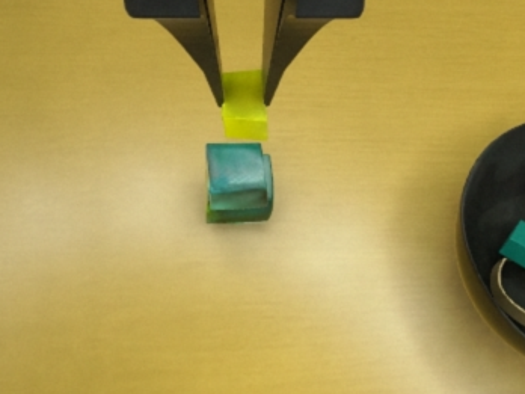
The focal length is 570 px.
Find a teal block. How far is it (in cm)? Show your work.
Position in the image: (239, 183)
Opposite edges: (234, 143), (238, 208)
Apparent size = √((238 − 234)² + (208 − 143)²) = 65 px
True size ≈ 3.9 cm
Depth = focal length × true size ÷ apparent size = 570 × 3.9 ÷ 65 = 34.2 cm
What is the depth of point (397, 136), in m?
0.426
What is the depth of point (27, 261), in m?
0.351
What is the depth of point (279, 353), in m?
0.344
